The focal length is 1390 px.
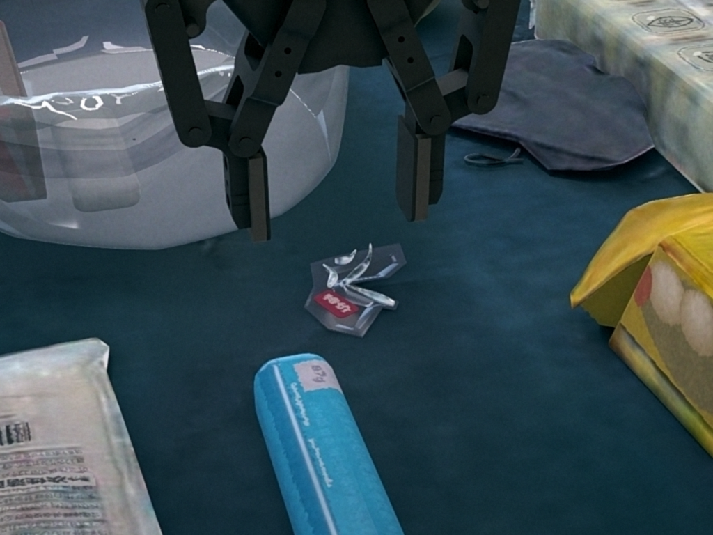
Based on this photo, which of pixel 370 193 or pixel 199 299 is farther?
pixel 370 193

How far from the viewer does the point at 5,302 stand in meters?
0.729

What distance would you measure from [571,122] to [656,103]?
0.174 feet

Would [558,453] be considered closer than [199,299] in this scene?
Yes

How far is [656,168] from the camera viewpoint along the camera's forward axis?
0.850 meters

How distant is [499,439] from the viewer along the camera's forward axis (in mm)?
634

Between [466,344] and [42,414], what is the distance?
0.211 metres

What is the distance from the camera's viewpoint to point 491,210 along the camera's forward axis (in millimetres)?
808

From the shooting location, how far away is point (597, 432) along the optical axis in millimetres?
637

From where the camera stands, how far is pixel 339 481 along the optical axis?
22.40 inches

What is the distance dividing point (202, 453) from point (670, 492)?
207 mm

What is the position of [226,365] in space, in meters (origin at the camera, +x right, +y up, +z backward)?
(-0.064, -0.048, -0.682)

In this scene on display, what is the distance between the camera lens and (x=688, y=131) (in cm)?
82.8

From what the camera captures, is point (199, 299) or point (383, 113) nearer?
point (199, 299)

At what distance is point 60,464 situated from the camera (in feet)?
1.965

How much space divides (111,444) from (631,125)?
0.410 m

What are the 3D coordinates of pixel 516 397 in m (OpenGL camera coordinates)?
(0.076, -0.062, -0.660)
